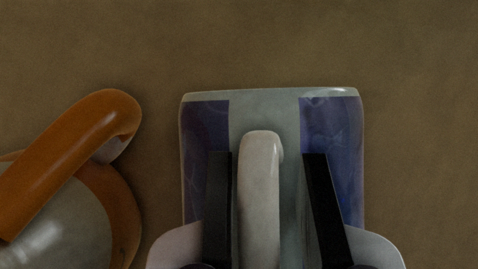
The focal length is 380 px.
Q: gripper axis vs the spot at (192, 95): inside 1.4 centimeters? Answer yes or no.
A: no
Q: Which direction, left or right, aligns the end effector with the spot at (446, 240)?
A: right
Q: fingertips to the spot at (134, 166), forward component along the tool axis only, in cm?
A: 6.3 centimeters
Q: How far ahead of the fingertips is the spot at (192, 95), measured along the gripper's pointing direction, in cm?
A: 3.5 centimeters
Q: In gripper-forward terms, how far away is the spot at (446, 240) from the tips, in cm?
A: 4.3 centimeters
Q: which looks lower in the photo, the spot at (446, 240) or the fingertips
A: the spot at (446, 240)
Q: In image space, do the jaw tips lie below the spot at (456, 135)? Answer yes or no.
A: yes
